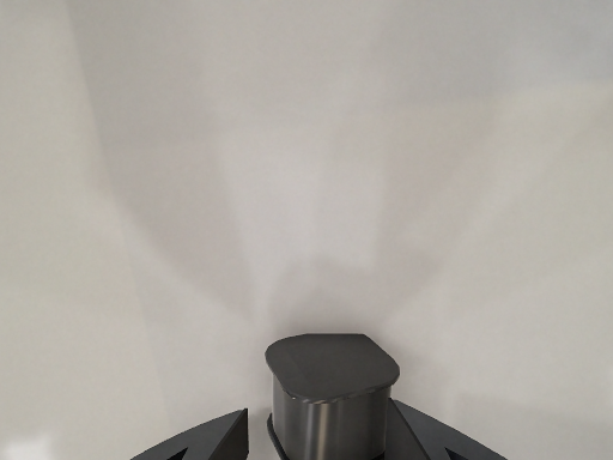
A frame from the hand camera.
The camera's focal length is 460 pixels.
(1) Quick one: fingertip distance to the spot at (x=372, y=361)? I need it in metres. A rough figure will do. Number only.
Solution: 0.02
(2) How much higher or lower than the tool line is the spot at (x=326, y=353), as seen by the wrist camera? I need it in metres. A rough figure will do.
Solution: up 0.01
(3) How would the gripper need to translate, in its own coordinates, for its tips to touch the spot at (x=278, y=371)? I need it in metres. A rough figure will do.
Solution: left 0.01, then up 0.01, then forward 0.01
